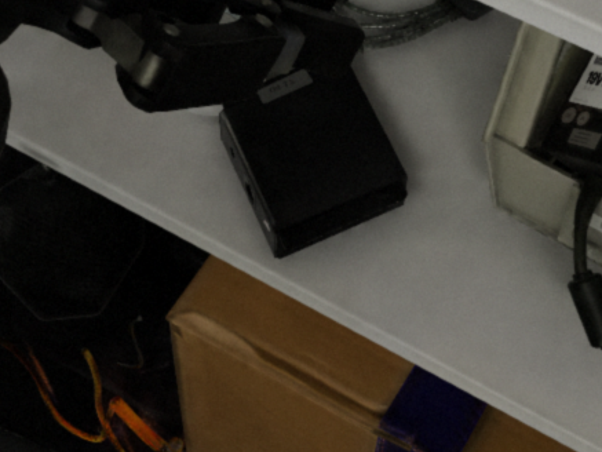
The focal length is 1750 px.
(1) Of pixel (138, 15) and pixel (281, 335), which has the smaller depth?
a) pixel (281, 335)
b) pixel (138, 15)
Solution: b)
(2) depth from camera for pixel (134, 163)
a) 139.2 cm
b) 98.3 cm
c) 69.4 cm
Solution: b)
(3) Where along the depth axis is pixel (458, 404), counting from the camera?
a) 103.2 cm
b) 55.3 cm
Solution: a)
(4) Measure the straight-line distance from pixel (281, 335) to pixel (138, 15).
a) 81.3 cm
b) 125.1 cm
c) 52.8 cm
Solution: c)
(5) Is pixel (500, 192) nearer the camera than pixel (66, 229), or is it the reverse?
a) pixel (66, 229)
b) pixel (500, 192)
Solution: b)
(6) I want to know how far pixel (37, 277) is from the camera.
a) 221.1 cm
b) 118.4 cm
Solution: b)
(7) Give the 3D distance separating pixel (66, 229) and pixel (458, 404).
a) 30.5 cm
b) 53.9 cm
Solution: a)
